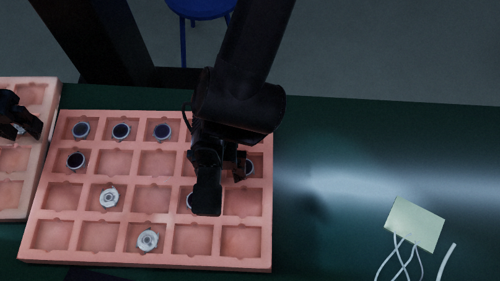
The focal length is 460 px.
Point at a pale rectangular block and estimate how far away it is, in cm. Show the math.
Location: (421, 218)
Edge pixels: (406, 241), (423, 208)
Size in the image = sqrt((423 - 406)**2 + (241 - 208)**2) = 37 px
Actual size ~ 7.7 cm
Depth = focal length * actual size / size in the image = 460 * 7.7 / 37 = 95.7 cm
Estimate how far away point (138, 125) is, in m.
1.058
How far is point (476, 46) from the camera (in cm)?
199.9
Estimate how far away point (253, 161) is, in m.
1.014
